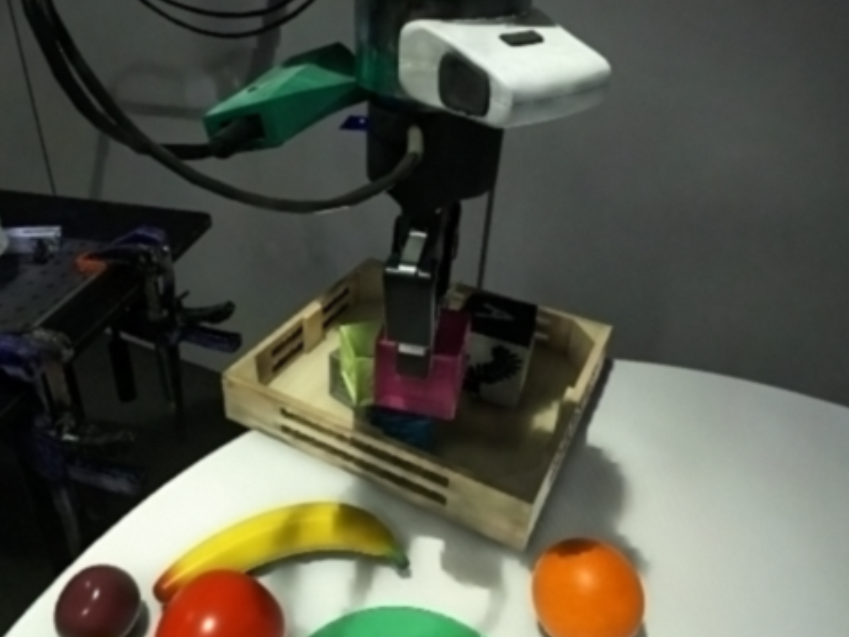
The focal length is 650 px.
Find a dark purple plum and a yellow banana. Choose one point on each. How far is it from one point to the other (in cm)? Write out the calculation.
Dark purple plum: pixel (109, 614), depth ≈ 41.6 cm
Yellow banana: pixel (278, 536), depth ≈ 48.1 cm
Offset in the image plane ≈ 10.3 cm
Depth offset = 48.1 - 41.6 = 6.5 cm
Straight-line distance = √(offset in the image plane² + depth offset²) = √(10.3² + 6.5²) = 12.2 cm
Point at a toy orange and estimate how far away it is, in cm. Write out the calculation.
Position in the image: (604, 611)
Opposite edges: (532, 596), (644, 596)
Size in pixels = 644 - 532 = 112 px
Physical size ≈ 7.0 cm
Depth = focal length × physical size / size in pixels = 650 × 7.0 / 112 = 40.6 cm
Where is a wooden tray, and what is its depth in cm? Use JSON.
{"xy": [499, 468], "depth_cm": 57.6}
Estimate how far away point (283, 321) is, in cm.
165.9
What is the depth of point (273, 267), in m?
1.59
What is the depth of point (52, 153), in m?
1.77
